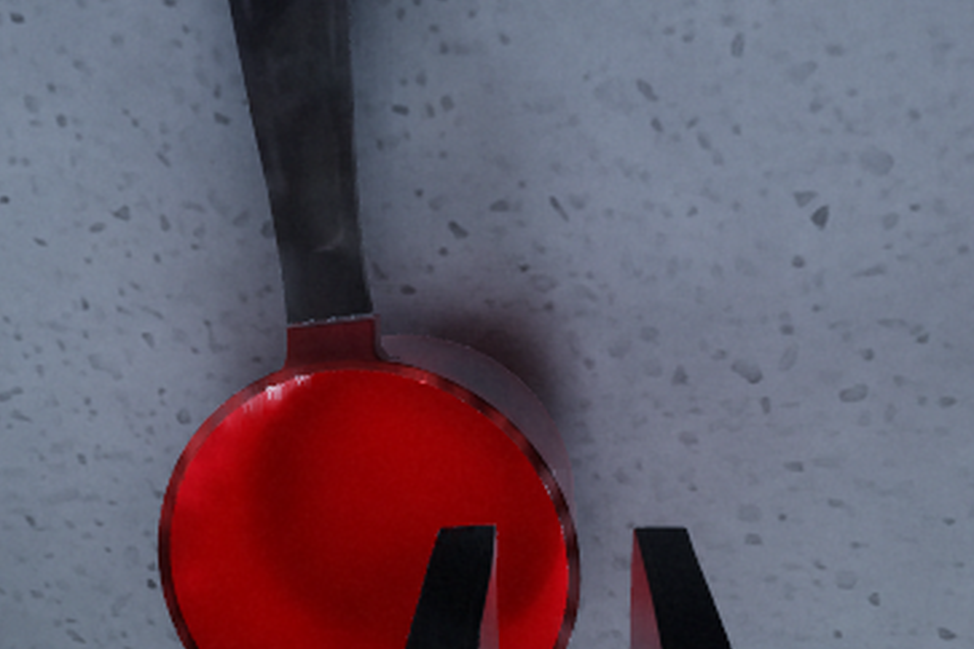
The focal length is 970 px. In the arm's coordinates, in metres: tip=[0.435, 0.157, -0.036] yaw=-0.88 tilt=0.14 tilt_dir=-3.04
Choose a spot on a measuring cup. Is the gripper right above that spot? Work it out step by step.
Measuring cup: pixel (285, 551)
Spot straight below the gripper: (583, 412)
Gap right in the image ~ -0.053 m
Gap up in the image ~ -0.025 m
Image right, in the arm's axes = (cos(yaw), sin(yaw)) = (cos(-0.88), sin(-0.88)) = (0.637, -0.771)
Image up, in the arm's axes = (-sin(yaw), cos(yaw)) = (0.771, 0.637)
Move = gap right * image right + gap up * image up = -0.053 * (0.637, -0.771) + (-0.025) * (0.771, 0.637) = (-0.053, 0.025) m
New position = tip + move = (0.435, 0.157) + (-0.053, 0.025) = (0.382, 0.182) m
Length of the move = sqrt((-0.053)**2 + 0.025**2) = 0.059 m
Lined up (within 0.02 m)? 0.059 >= 0.02, so no
